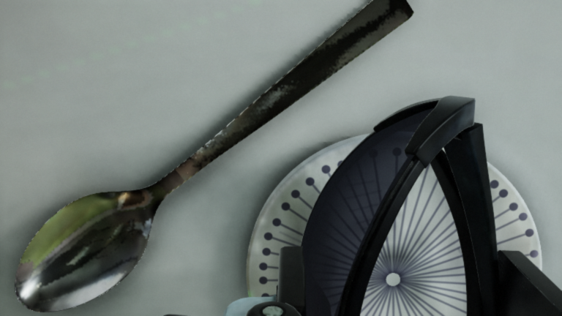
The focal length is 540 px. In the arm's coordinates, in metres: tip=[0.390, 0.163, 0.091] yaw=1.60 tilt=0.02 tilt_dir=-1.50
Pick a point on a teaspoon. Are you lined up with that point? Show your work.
Teaspoon: pixel (64, 244)
Going straight down, the gripper lands at: (383, 242)
Offset right in the image ≈ -0.113 m
Offset up in the image ≈ -0.005 m
Image right, in the arm's axes = (cos(yaw), sin(yaw)) = (cos(1.60), sin(1.60)) = (-0.029, 1.000)
Image up, in the arm's axes = (-sin(yaw), cos(yaw)) = (-1.000, -0.029)
Move = offset right × image right + offset up × image up = -0.113 × (-0.029, 1.000) + (-0.005) × (-1.000, -0.029) = (0.008, -0.113) m
New position = tip + move = (0.390, 0.163) + (0.008, -0.113) = (0.398, 0.050) m
Distance to move = √(0.008² + (-0.113)²) = 0.113 m
Lined up (within 0.02 m)? 0.113 ≥ 0.02, so no
